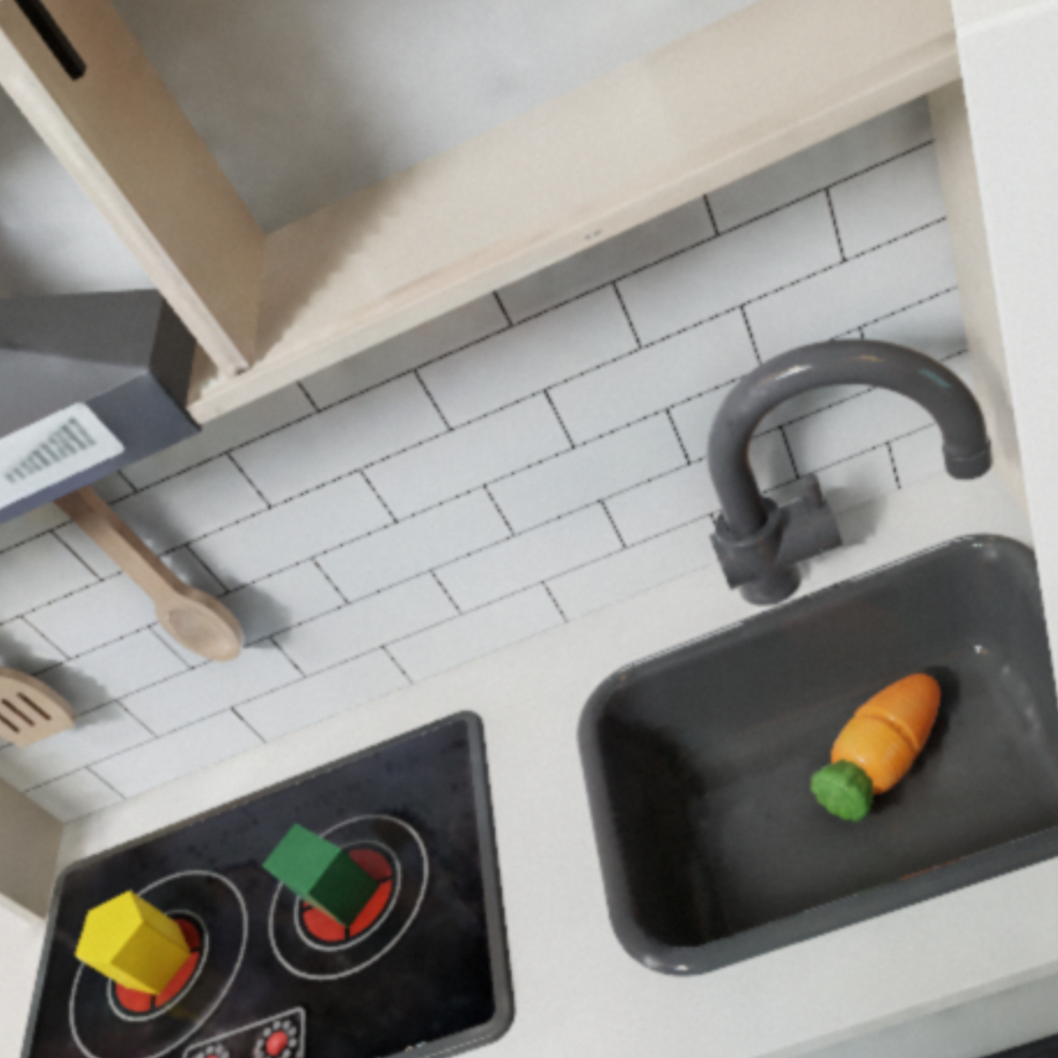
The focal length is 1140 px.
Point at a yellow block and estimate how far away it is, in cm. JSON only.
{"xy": [149, 941], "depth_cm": 57.0}
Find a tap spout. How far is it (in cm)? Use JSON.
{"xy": [869, 362], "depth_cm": 48.0}
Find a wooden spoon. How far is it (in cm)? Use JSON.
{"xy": [190, 610], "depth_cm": 56.7}
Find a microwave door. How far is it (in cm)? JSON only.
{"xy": [1033, 86], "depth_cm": 11.8}
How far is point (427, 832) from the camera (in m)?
0.584
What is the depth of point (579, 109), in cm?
43.0
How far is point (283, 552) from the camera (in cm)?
58.1
